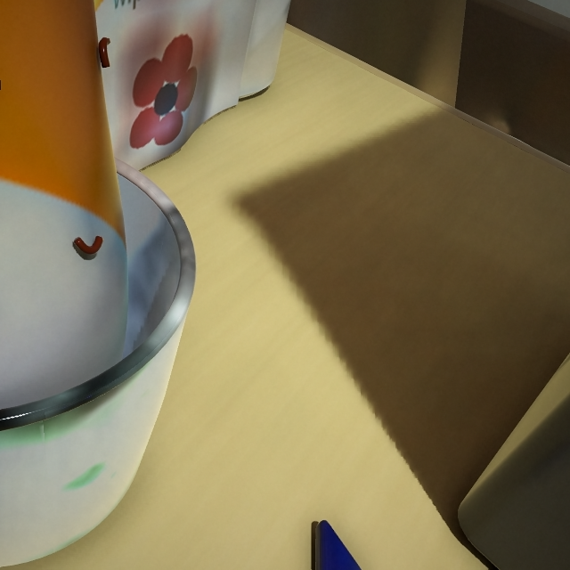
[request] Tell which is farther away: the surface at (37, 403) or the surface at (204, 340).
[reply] surface at (204, 340)
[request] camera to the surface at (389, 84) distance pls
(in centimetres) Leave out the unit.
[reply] 44.8
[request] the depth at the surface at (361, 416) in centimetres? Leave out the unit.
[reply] 22.2
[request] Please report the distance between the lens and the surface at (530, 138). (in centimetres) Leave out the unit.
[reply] 103.4
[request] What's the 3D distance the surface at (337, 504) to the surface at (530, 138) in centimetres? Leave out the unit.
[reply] 100.4
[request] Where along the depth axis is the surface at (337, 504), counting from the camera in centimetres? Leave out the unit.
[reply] 19.4
